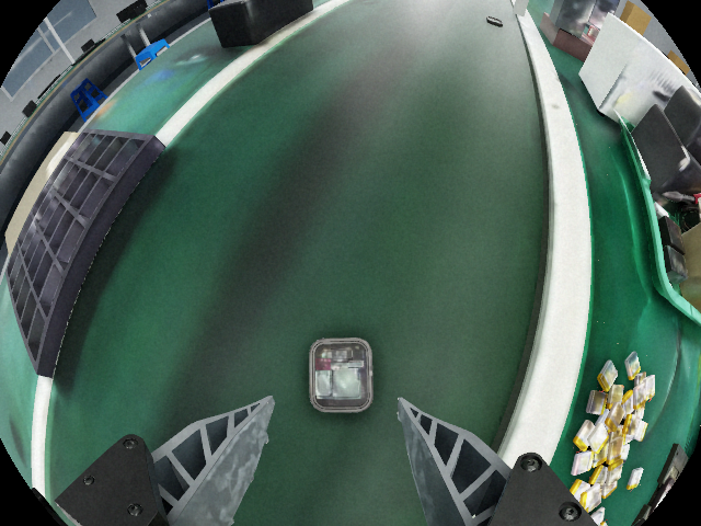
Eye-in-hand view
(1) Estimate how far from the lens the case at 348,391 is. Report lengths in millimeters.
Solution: It's roughly 139mm from the lens.
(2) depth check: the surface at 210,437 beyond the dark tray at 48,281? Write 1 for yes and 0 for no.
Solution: 0
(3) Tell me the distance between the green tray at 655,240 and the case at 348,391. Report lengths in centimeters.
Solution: Roughly 29.6cm.
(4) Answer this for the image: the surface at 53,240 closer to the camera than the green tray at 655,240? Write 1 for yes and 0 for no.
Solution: 0
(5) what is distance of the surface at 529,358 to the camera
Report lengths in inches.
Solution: Roughly 5.3in from the viewpoint.
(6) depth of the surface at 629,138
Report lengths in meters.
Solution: The surface at 629,138 sits about 0.178m away.
